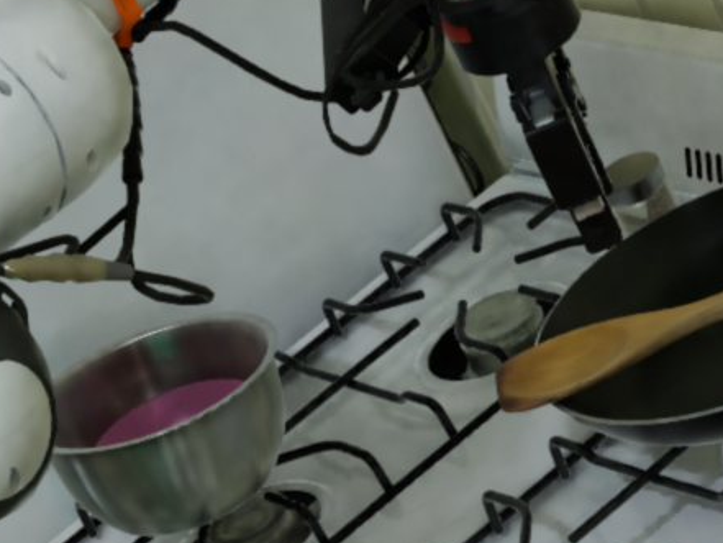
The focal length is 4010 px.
Relative to the camera, the stove grate at column 622, row 468 sits at a depth of 2.43 meters.
Measured from the camera, the wooden spoon at column 587, row 348 is 2.44 meters away.
Looking through the camera, point column 431, row 363 is about 2.87 meters away.
Seen from the camera, of point column 592, row 319 and point column 407, row 100 the further one is point column 407, row 100.
